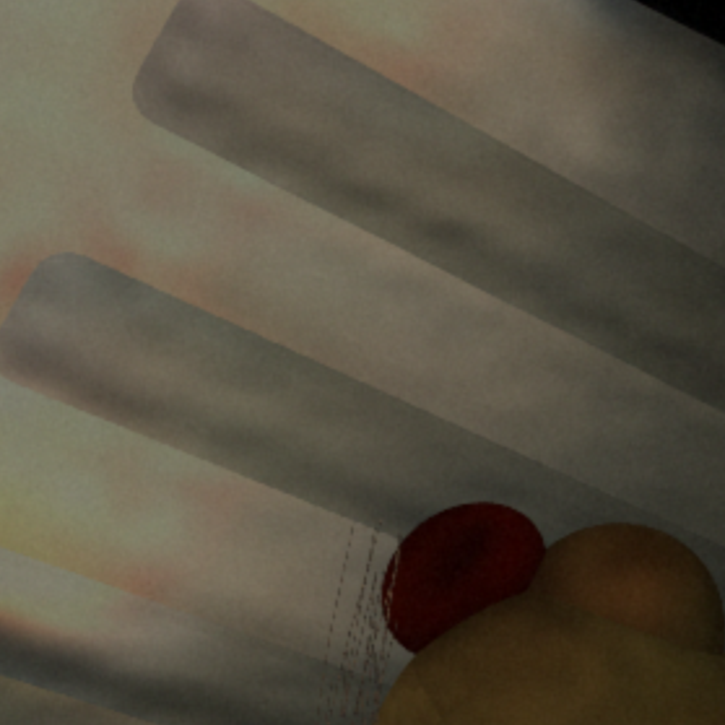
measured depth of the point at (656, 640) (cm)	12.1
depth to the point at (656, 624) (cm)	12.2
estimated depth of the point at (663, 596) (cm)	12.2
sensor-to-point at (427, 598) distance (cm)	12.6
the point at (598, 544) camera range (cm)	12.6
the point at (562, 676) depth from viewpoint (cm)	11.7
